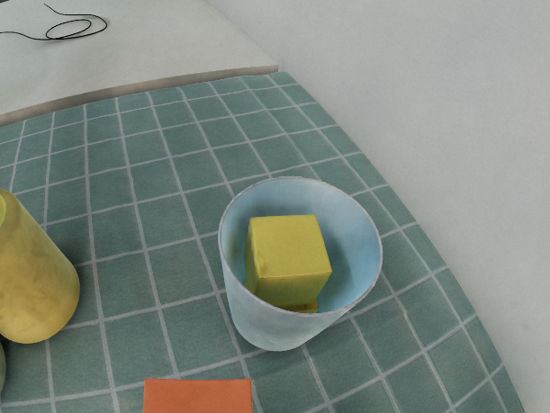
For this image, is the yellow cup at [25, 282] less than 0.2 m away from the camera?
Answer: Yep.
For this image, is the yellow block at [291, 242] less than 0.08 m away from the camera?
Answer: Nope.
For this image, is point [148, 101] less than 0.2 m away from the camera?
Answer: Nope.
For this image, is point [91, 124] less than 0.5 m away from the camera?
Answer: Yep.
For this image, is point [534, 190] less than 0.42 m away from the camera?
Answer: Yep.
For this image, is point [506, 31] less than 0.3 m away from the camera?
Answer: Yep.
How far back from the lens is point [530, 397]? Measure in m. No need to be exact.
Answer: 0.17
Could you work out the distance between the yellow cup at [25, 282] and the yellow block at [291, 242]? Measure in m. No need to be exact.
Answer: 0.14
